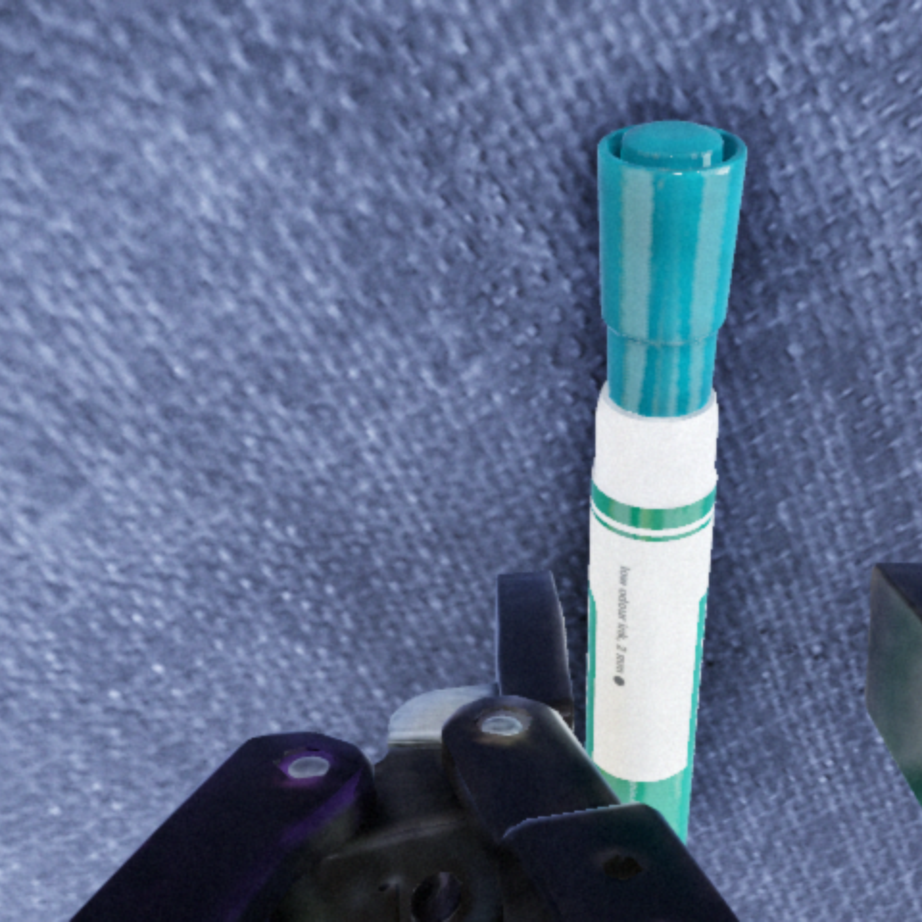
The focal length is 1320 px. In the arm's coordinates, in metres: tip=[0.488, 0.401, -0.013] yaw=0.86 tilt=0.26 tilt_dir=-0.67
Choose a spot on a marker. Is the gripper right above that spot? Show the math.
Marker: pixel (655, 529)
Spot straight below the gripper: (692, 573)
Error right in the picture ≈ -0.006 m
Error up in the picture ≈ 0.010 m
Picture right, in the arm's axes = (cos(yaw), sin(yaw)) = (cos(0.86), sin(0.86)) = (0.652, 0.758)
Picture up, in the arm's axes = (-sin(yaw), cos(yaw)) = (-0.758, 0.652)
Move = error right × picture right + error up × picture up = -0.006 × (0.652, 0.758) + 0.010 × (-0.758, 0.652) = (-0.011, 0.002) m
Goal = tip + move = (0.488, 0.401) + (-0.011, 0.002) = (0.477, 0.403) m
Length of the move = √((-0.011)² + 0.002²) = 0.011 m
Lined up (within 0.02 m)? 0.011 < 0.02, so yes
